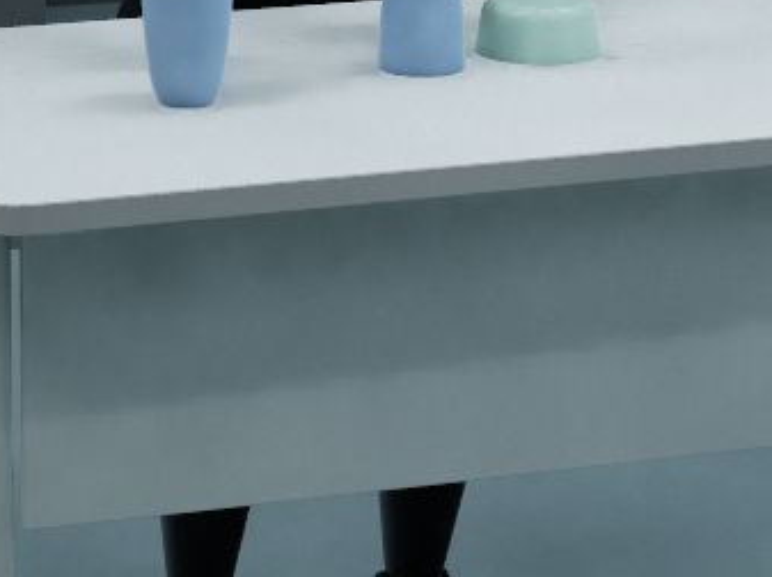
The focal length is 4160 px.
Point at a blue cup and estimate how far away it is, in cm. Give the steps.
Location: (418, 17)
Edges: (380, 8), (462, 8)
Span in the image = 462 - 380 = 82 px
Actual span ≈ 7.0 cm
Depth = focal length * actual span / span in the image = 4160 * 7.0 / 82 = 355.1 cm
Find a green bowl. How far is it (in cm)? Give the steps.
Location: (521, 14)
Edges: (479, 26), (599, 26)
Span in the image = 599 - 479 = 120 px
Actual span ≈ 10.5 cm
Depth = focal length * actual span / span in the image = 4160 * 10.5 / 120 = 364.0 cm
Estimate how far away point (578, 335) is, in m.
3.65
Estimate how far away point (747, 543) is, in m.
4.67
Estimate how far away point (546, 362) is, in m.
3.65
